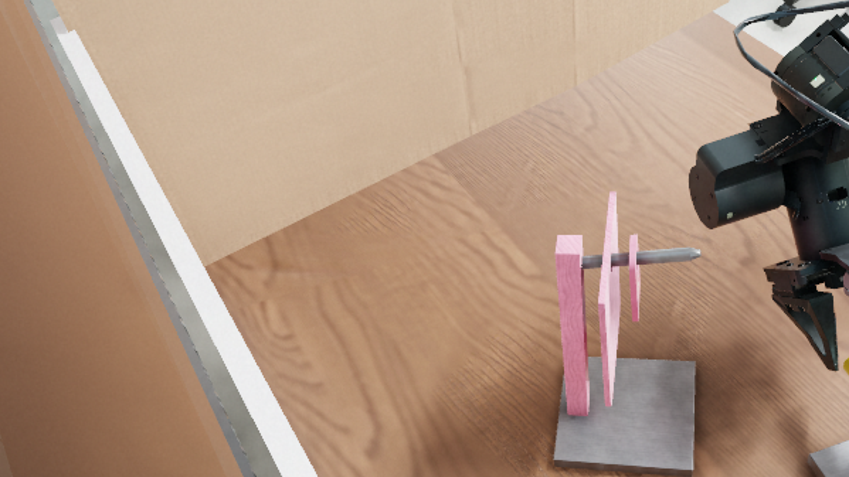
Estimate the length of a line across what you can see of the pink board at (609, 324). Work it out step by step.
Real size ≈ 18.5 cm
Endpoints: (609, 192), (609, 405)
Size in the image = 405 - 192 = 213 px
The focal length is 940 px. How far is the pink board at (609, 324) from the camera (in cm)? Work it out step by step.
Distance = focal length × real size / size in the image = 940 × 18.5 / 213 = 81.6 cm
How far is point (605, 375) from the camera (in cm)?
80.1
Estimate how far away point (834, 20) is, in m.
0.73
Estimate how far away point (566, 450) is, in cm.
92.6
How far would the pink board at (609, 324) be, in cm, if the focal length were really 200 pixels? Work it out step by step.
Distance = focal length × real size / size in the image = 200 × 18.5 / 213 = 17.4 cm
